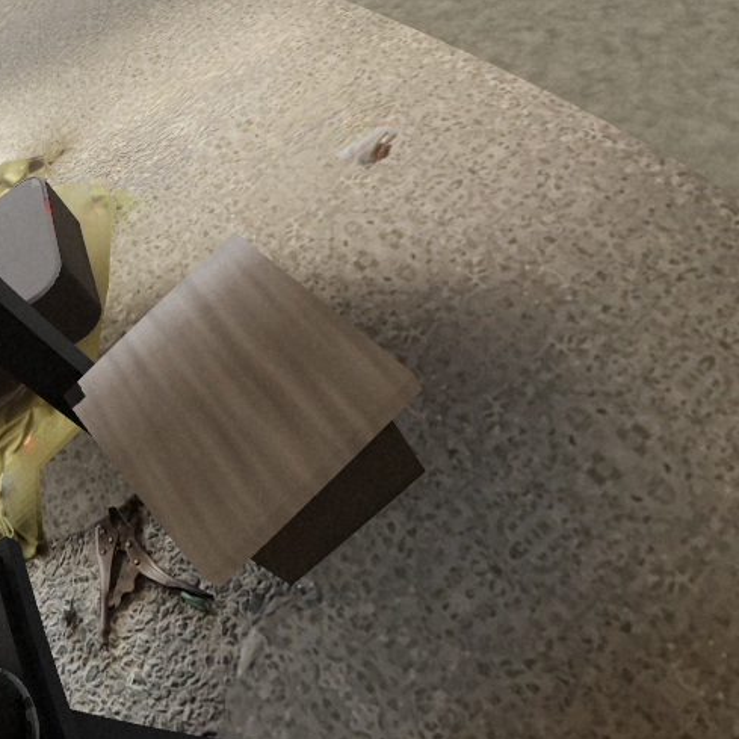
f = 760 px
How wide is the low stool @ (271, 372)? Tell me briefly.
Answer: The width of the low stool @ (271, 372) is about 223 millimeters.
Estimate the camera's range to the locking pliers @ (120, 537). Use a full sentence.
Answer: From the lens, the locking pliers @ (120, 537) are about 801 millimeters away.
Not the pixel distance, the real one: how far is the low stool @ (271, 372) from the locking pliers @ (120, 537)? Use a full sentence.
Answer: The low stool @ (271, 372) and the locking pliers @ (120, 537) sit about 324 millimeters from each other.
